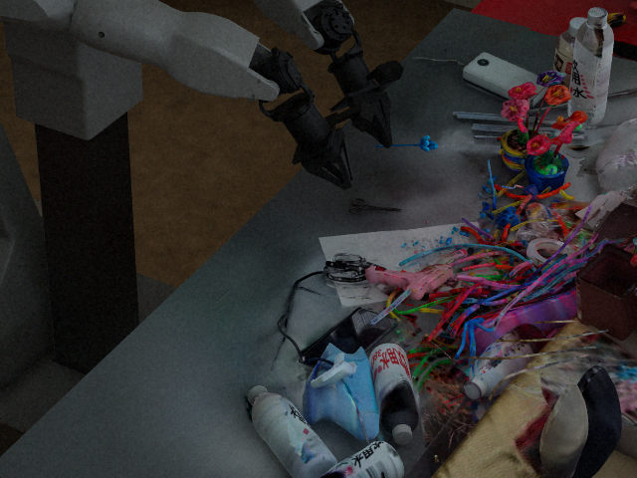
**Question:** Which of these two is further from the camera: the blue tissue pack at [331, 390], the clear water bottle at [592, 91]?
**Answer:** the clear water bottle

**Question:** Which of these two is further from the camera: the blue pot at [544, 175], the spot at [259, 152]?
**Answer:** the spot at [259, 152]

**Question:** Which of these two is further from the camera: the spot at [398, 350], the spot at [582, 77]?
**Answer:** the spot at [582, 77]

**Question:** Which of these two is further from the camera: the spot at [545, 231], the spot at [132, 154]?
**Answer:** the spot at [132, 154]

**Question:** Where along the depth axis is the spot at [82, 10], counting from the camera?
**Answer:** around 2.9 m

